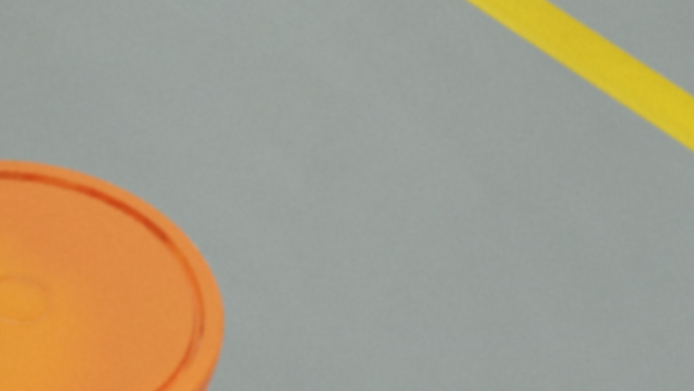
far object the spot at (108, 190) vs the spot at (548, 198): The spot at (548, 198)
the spot at (640, 149) camera range: 1.80 m
the spot at (538, 96) distance from lens: 1.83 m
line length the spot at (566, 168) to the spot at (640, 149): 0.06 m
the spot at (676, 110) distance from viewpoint: 1.85 m
the spot at (566, 168) distance from lens: 1.77 m
